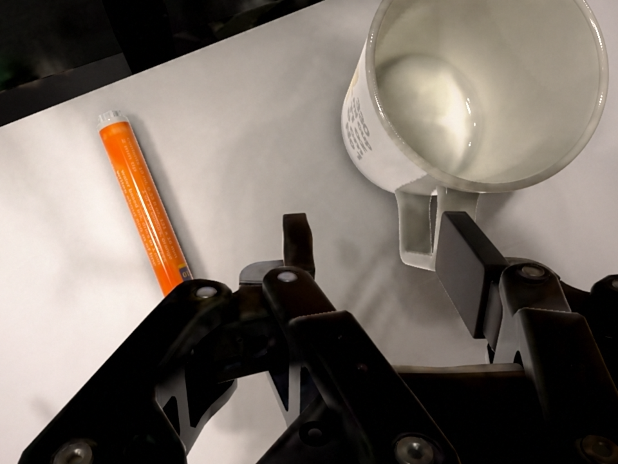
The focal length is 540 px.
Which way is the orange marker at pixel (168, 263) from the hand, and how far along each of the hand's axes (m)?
left by 0.080 metres, down by 0.050 metres, forward by 0.076 metres

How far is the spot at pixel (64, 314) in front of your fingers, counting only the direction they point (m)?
0.075 metres

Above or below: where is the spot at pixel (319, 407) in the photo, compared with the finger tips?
below

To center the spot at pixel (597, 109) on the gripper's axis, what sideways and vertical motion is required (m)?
right by 0.093 metres, up by 0.030 metres

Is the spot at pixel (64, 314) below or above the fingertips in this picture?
below

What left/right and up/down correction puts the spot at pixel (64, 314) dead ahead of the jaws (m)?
left by 0.134 metres, down by 0.077 metres

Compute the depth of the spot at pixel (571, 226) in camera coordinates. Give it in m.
0.298 metres

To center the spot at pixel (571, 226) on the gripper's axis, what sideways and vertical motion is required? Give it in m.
right by 0.134 metres, down by 0.049 metres

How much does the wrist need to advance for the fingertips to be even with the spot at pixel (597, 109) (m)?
0.051 metres

